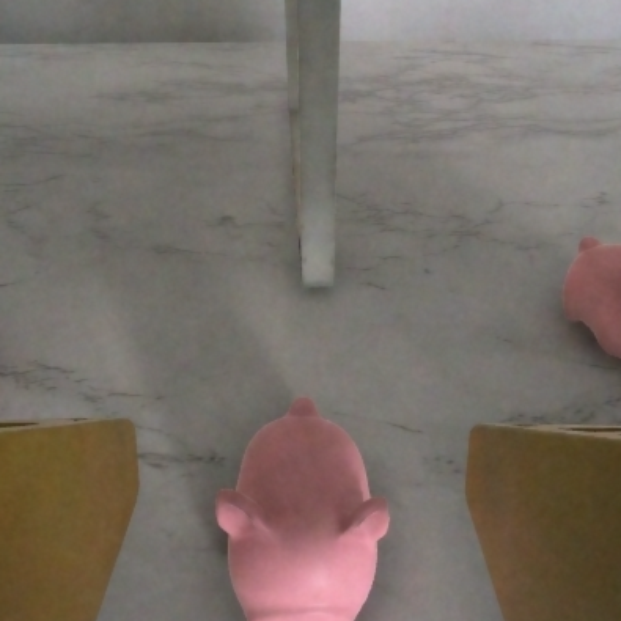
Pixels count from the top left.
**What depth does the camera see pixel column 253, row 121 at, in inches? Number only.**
14.1

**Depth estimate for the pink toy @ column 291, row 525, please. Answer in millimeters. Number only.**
100

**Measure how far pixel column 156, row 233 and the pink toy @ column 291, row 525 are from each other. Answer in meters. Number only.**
0.171

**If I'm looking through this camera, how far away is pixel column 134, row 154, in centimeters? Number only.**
31.2

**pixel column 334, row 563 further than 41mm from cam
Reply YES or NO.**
YES

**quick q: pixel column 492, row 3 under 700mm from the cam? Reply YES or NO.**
YES

